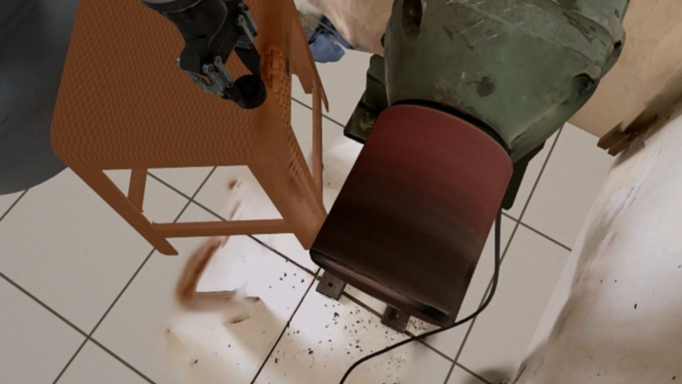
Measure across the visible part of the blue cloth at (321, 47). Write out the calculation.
Real size ~ 8.4 cm
Edge pixels: (312, 38), (335, 62)
Size in pixels = sqrt((335 - 312)**2 + (62 - 38)**2) = 33 px
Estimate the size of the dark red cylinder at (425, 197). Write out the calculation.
Real size ~ 9.7 cm
Edge pixels: (375, 298), (464, 120)
Size in pixels = sqrt((464 - 375)**2 + (298 - 120)**2) = 199 px
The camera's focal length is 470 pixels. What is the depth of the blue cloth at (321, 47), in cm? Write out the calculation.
Depth = focal length * real size / size in pixels = 470 * 8.4 / 33 = 119.6 cm
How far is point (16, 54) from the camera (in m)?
0.839
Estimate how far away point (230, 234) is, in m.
0.864
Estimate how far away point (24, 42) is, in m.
0.848
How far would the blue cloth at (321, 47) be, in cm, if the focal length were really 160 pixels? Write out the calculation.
Depth = focal length * real size / size in pixels = 160 * 8.4 / 33 = 40.7 cm
